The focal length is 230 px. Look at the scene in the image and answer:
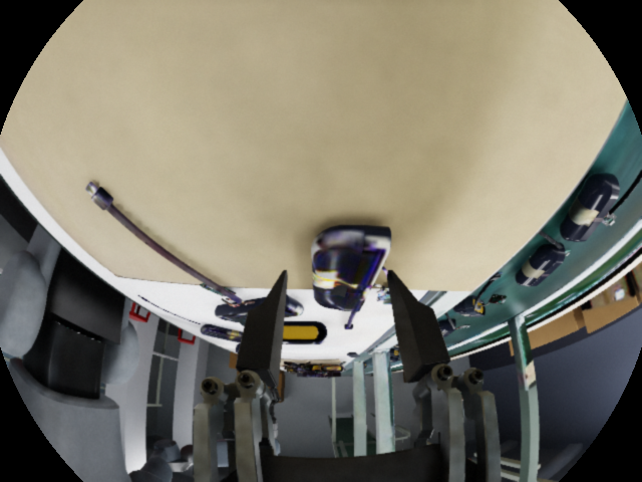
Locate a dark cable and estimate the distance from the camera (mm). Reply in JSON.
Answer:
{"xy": [106, 202], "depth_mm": 87}

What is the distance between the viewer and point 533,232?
105 mm

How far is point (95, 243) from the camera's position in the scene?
13.0 cm

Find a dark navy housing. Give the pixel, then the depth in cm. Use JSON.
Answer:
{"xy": [550, 258], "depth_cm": 18.0}

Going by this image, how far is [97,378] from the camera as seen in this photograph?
187 millimetres

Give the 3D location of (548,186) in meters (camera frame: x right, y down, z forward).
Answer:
(0.116, -0.028, 0.076)

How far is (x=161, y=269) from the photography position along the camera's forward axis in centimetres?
16.2

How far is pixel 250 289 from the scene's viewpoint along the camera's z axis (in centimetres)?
19.6

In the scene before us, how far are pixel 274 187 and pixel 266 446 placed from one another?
0.10 metres

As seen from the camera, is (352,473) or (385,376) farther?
(385,376)

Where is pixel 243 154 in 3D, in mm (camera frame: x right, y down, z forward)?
(-29, -33, 80)

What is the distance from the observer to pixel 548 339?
2.945ft

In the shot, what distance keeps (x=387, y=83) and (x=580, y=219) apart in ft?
0.79

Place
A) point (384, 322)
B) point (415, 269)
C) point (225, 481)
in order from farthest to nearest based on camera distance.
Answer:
point (384, 322)
point (415, 269)
point (225, 481)

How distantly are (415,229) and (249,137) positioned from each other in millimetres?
93

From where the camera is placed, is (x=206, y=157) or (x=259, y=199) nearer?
(x=206, y=157)

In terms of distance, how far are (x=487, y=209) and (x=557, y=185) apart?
1.81 inches

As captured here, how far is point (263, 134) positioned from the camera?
7.4 cm

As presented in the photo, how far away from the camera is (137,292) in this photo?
22.9 centimetres
